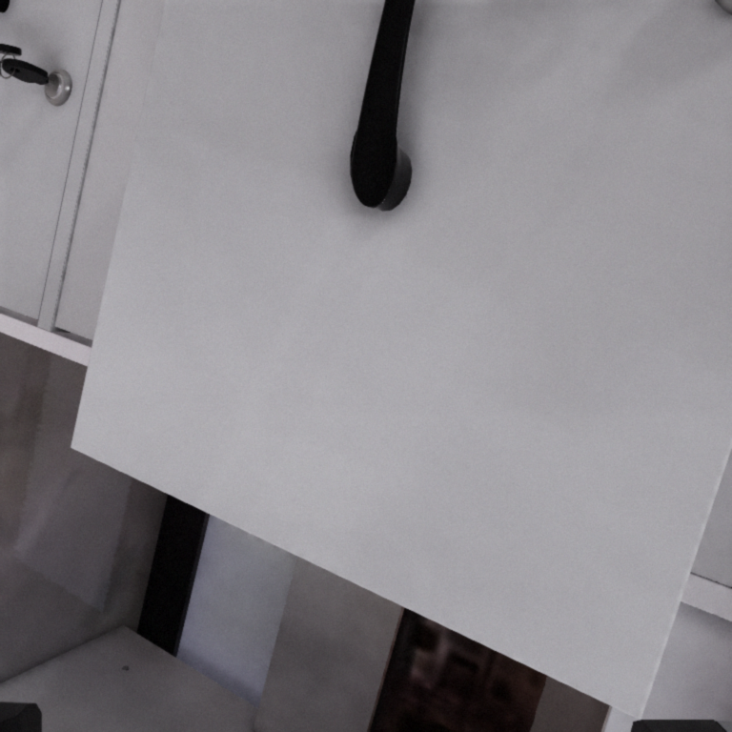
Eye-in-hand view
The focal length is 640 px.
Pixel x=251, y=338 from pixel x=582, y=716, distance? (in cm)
about 66.4 cm

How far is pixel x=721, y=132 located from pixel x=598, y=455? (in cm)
about 6.8 cm

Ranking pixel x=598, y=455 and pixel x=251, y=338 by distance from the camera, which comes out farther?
pixel x=251, y=338

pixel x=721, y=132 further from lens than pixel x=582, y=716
no

